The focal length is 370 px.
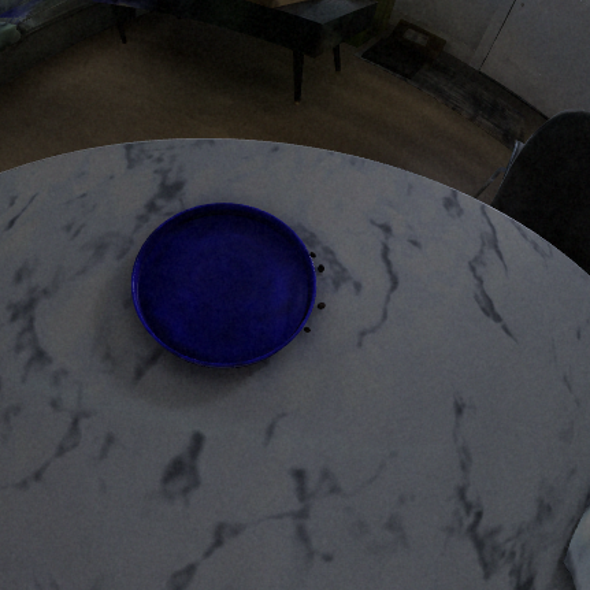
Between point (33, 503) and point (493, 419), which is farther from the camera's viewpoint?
point (493, 419)

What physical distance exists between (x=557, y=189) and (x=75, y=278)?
67.7 centimetres

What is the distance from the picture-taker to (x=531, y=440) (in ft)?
0.537

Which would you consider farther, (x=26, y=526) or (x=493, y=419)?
(x=493, y=419)

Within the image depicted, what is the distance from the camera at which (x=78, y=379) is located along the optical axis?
0.138 metres

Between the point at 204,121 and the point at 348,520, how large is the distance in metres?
1.420

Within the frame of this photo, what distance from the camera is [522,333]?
193mm

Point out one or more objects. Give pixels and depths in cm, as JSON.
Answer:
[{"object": "blue lid", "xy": [208, 270], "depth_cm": 17.0}]

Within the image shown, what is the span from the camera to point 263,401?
15.1 centimetres

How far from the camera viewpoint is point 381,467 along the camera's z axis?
5.77 inches

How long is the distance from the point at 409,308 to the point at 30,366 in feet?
0.624

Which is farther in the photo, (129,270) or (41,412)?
(129,270)

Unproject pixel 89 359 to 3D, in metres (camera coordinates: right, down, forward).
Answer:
(-0.091, 0.029, 0.143)

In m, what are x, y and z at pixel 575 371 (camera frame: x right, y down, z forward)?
(0.187, 0.050, 0.189)

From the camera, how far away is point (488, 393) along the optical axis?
0.171 meters

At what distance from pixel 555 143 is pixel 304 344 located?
0.579m

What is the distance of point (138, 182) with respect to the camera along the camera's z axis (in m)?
0.191

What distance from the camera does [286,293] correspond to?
172mm
